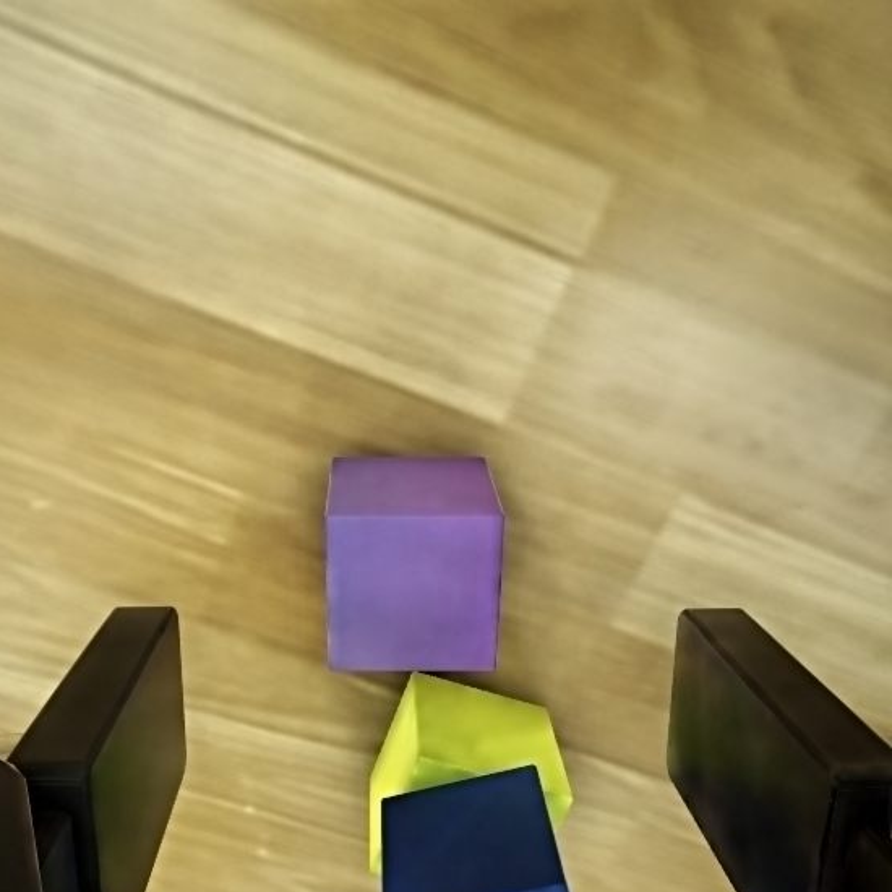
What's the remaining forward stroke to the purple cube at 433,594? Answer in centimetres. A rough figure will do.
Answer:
2 cm
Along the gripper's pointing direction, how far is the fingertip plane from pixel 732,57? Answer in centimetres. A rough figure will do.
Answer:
4 cm
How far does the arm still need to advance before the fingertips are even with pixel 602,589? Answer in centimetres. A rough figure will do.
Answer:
5 cm
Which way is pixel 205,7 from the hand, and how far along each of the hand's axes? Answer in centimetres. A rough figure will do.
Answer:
3 cm left, 8 cm up and 4 cm forward
